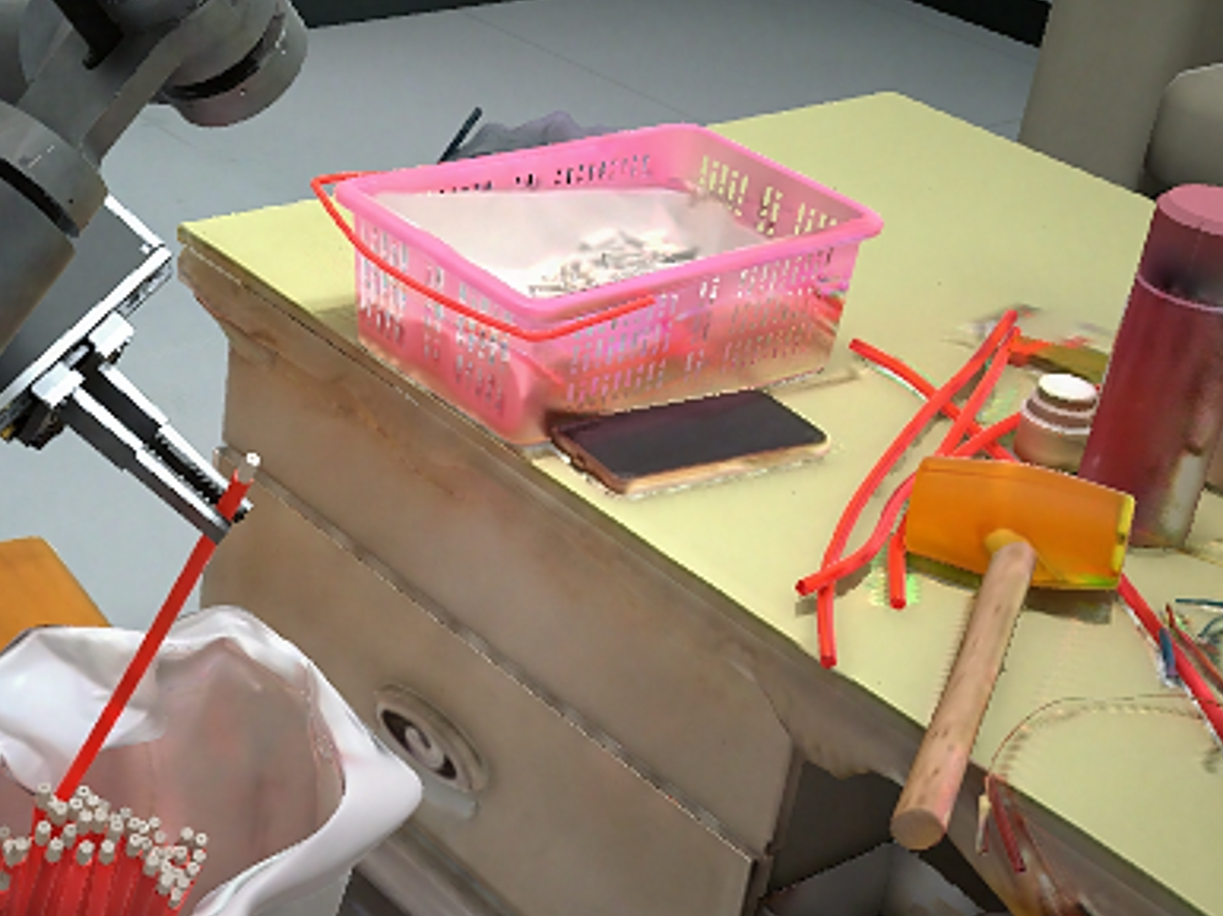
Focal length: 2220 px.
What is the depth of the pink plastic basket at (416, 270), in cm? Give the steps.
Physical size ≈ 33.7 cm
Edges: (358, 320), (858, 246)
Size in pixels = √((858 − 358)² + (320 − 246)²) = 505 px
Depth = focal length × physical size / size in pixels = 2220 × 33.7 / 505 = 148.1 cm
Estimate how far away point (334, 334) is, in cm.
150.4
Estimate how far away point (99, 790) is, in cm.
145.8
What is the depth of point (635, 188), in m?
1.593
